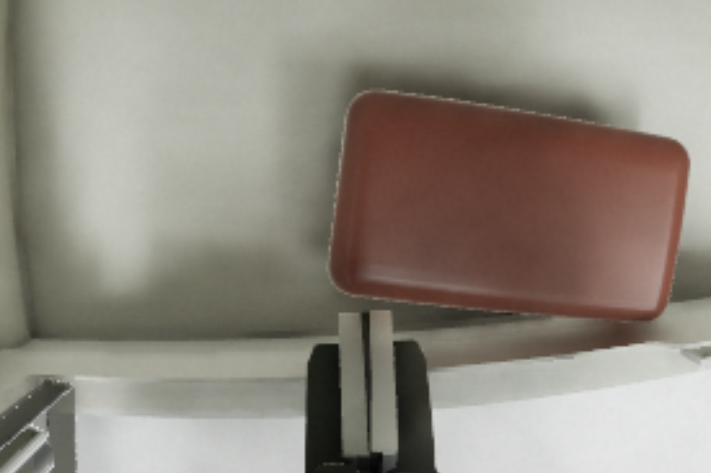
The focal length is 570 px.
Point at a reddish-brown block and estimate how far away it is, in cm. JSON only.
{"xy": [448, 192], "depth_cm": 14.1}
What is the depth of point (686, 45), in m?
0.174
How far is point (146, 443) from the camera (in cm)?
19.2
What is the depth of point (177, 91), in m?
0.175
